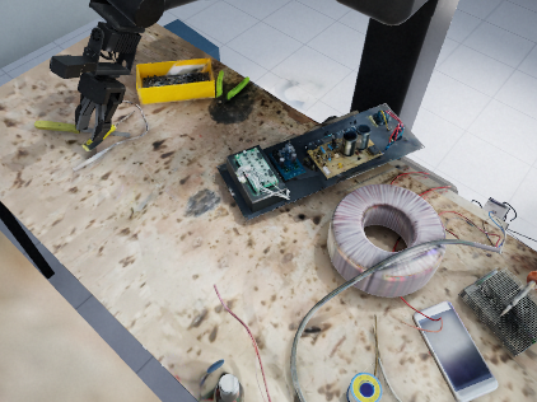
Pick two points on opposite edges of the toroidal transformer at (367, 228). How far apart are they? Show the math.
Real span ≈ 20.7 cm
Opposite edges: (327, 244), (430, 205)
Span in the image = sqrt((430 - 327)^2 + (244 - 205)^2) = 110 px
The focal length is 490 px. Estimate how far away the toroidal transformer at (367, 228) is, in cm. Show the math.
Distance = focal length * real span / span in the image = 490 * 20.7 / 110 = 92.2 cm
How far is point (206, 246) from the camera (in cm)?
94.6
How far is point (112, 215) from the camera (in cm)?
98.3
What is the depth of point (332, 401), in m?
0.768
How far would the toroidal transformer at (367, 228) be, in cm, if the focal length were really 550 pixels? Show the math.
Distance = focal length * real span / span in the image = 550 * 20.7 / 110 = 103.5 cm
